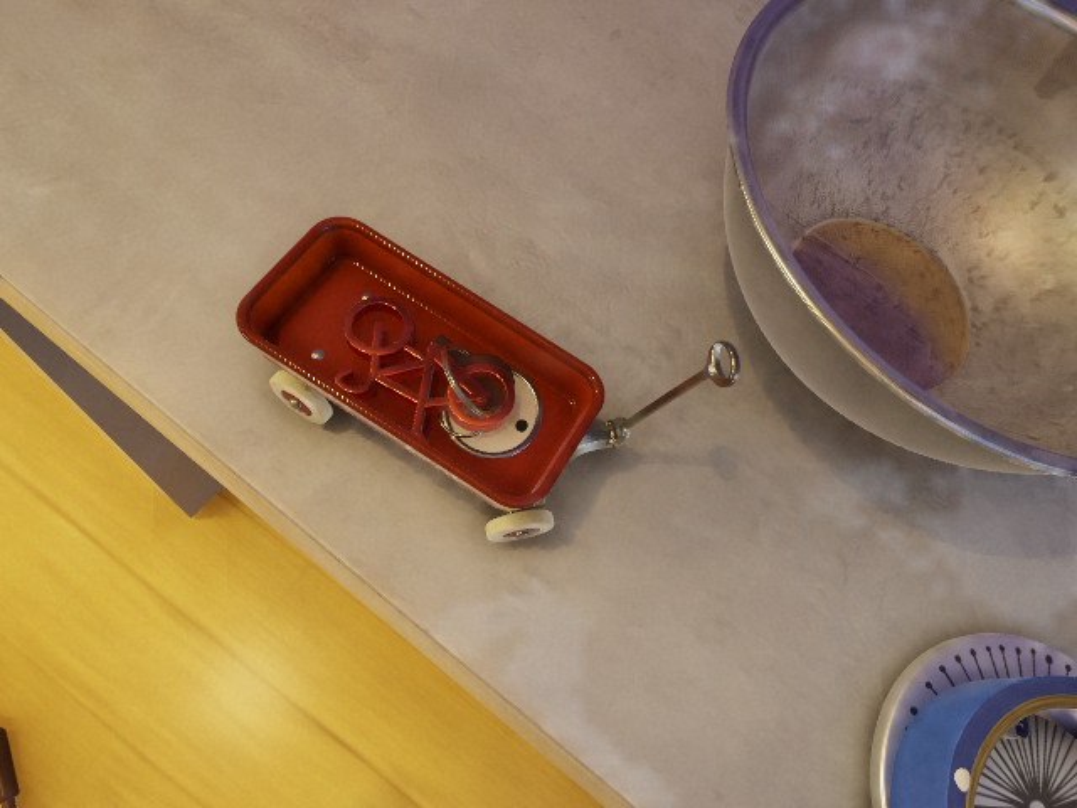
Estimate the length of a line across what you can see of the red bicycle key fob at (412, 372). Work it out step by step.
True span ≈ 5.5 cm
Edges: (343, 328), (498, 428)
Apparent span = √((498 - 343)² + (428 - 328)²) = 184 px
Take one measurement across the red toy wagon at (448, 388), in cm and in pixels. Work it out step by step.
True span ≈ 11.8 cm
Edges: (235, 318), (622, 445)
Apparent span = √((622 - 235)² + (445 - 318)²) = 407 px
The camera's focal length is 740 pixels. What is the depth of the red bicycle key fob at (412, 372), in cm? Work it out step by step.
Depth = focal length · true span / apparent span = 740 · 5.5 / 184 = 22.1 cm
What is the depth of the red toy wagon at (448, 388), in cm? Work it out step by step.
Depth = focal length · true span / apparent span = 740 · 11.8 / 407 = 21.5 cm
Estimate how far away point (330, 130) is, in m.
0.283
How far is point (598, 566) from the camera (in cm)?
23.6
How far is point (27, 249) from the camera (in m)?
0.241
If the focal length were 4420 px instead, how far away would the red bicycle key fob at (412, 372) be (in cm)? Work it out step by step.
Depth = focal length · true span / apparent span = 4420 · 5.5 / 184 = 132.1 cm
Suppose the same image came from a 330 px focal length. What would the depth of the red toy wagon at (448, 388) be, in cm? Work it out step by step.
Depth = focal length · true span / apparent span = 330 · 11.8 / 407 = 9.6 cm
